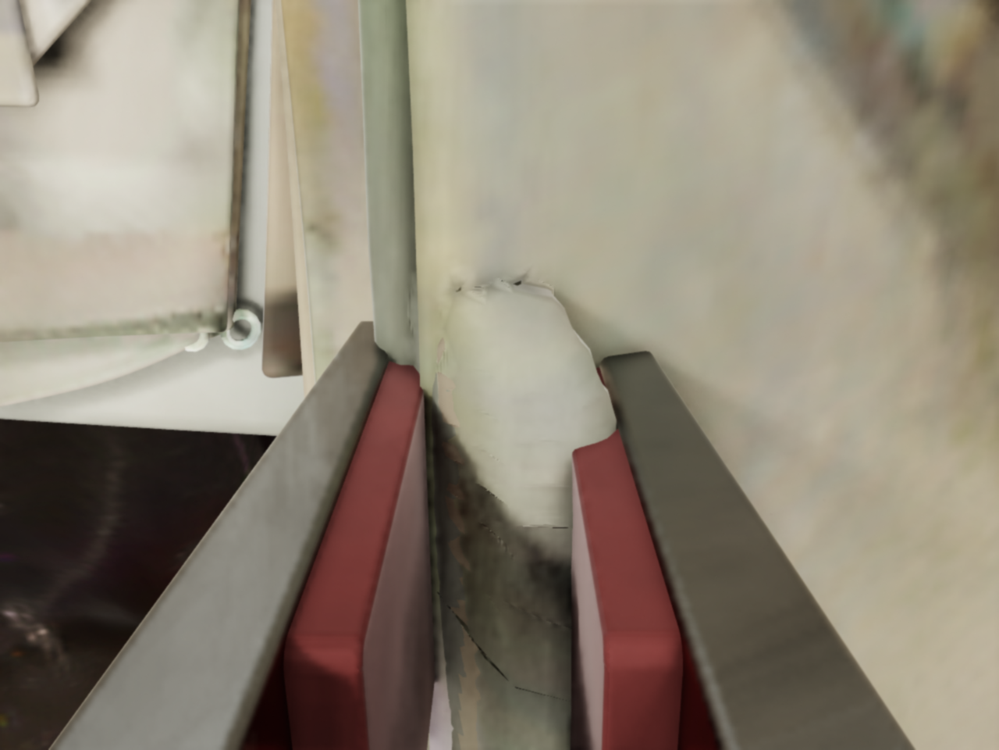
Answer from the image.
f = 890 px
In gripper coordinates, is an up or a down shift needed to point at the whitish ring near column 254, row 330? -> Move the gripper down.
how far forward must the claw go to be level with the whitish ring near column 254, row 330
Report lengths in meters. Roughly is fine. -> Something like 0.20 m.
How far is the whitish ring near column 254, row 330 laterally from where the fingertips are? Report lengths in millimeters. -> 78 mm to the left, roughly.
